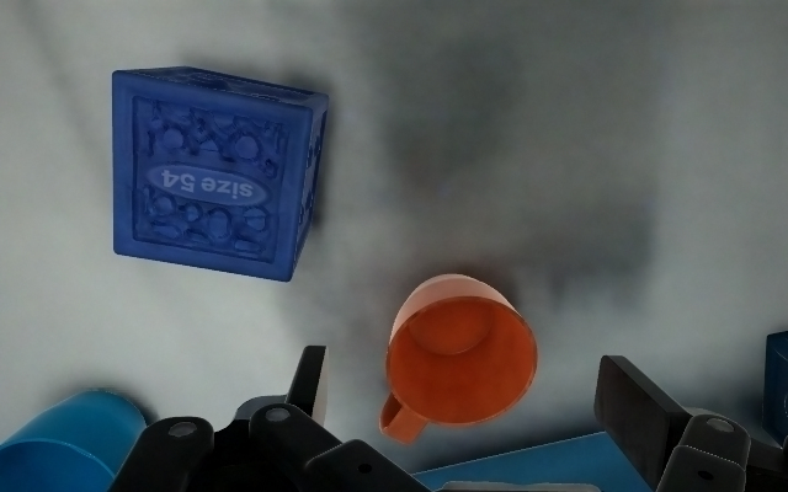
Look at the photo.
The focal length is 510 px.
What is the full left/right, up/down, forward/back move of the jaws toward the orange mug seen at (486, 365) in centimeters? right 2 cm, down 2 cm, forward 4 cm
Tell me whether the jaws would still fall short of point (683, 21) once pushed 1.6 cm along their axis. yes
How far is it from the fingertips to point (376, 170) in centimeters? 8 cm
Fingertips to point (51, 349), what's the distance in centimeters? 18 cm
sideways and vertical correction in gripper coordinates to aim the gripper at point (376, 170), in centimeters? left 3 cm, up 6 cm
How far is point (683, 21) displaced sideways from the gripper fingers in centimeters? right 8 cm
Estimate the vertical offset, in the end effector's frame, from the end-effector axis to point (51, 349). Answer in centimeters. down 2 cm
